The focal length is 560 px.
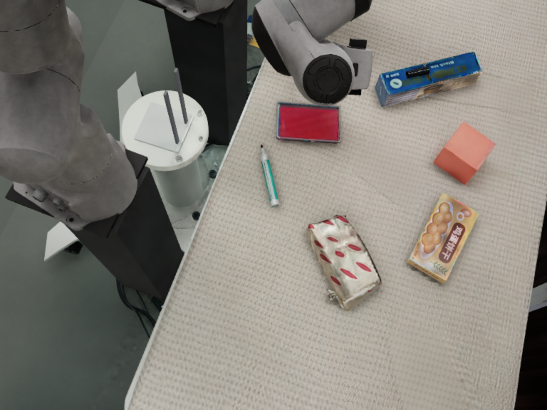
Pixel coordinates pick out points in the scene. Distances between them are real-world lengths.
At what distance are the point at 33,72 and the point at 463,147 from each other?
2.408ft

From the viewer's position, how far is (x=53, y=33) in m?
0.581

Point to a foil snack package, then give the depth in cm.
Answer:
(357, 283), 96.7 cm

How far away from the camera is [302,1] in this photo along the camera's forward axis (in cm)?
76.2

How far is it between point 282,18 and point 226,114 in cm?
79.8

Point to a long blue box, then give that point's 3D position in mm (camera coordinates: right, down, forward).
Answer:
[467,71], at (386, -265, 1116)

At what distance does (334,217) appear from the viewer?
1.007 meters

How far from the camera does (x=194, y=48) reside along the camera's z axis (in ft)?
4.319

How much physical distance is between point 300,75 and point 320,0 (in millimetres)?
104

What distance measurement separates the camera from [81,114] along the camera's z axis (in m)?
0.829

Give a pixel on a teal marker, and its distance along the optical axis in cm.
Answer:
(273, 193), 104.1 cm

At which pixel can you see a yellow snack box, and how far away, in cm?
(451,228), 102.7 cm

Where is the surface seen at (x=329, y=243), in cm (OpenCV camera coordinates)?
(9.8, 6.7, 99.0)

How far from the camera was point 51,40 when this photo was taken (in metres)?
0.586

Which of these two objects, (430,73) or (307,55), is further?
(430,73)

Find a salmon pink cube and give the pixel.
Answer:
[473, 146]

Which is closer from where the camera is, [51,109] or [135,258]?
[51,109]

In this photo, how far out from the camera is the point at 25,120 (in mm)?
660

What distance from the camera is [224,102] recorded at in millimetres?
1499

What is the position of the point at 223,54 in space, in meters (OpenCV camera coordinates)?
(-0.114, -0.347, 1.293)

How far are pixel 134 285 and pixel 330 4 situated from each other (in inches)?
41.59

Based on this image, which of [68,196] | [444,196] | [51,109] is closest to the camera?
[51,109]

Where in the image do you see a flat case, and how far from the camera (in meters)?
(288, 117), 1.100 meters
